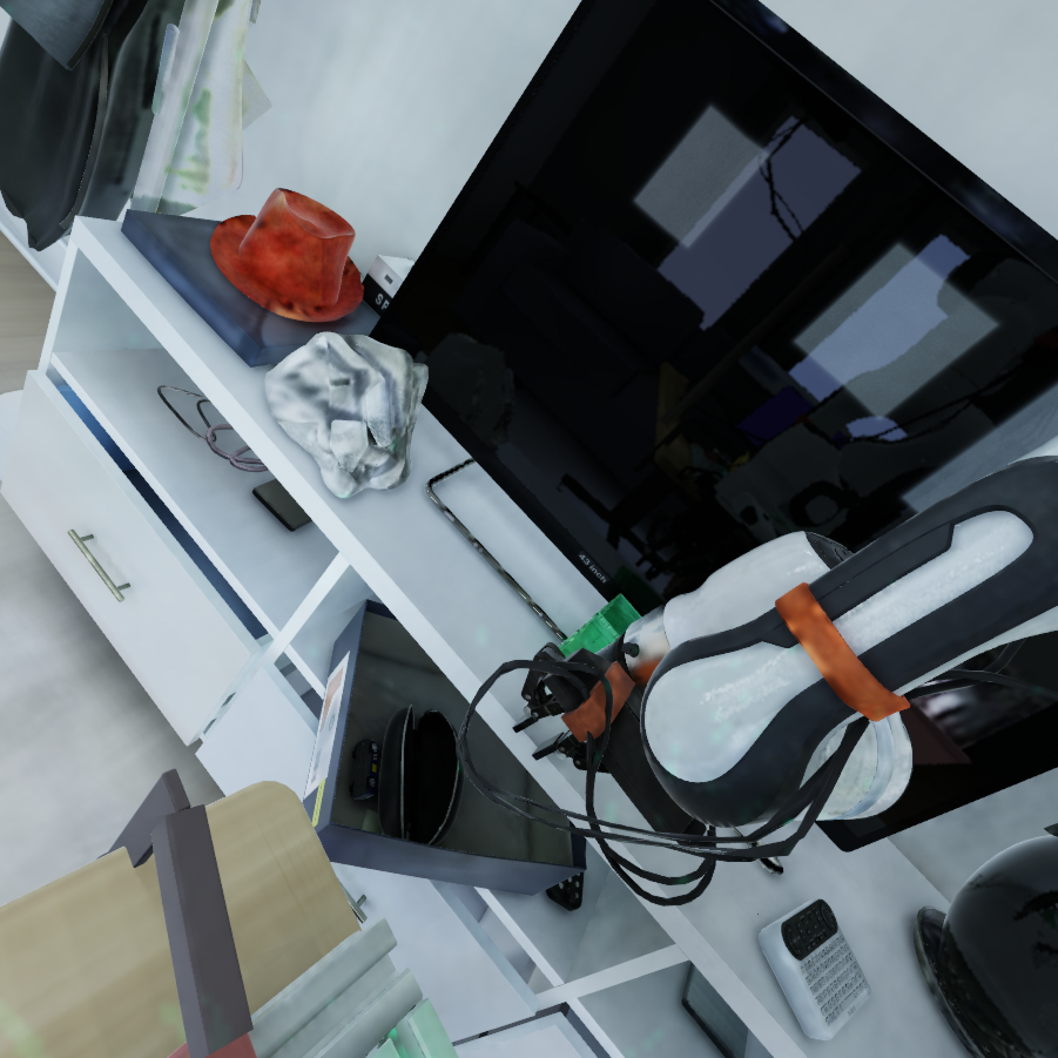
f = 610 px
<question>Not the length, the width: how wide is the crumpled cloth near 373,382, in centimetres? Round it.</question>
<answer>19 centimetres.</answer>
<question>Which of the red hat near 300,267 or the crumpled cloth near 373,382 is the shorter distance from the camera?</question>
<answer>The crumpled cloth.</answer>
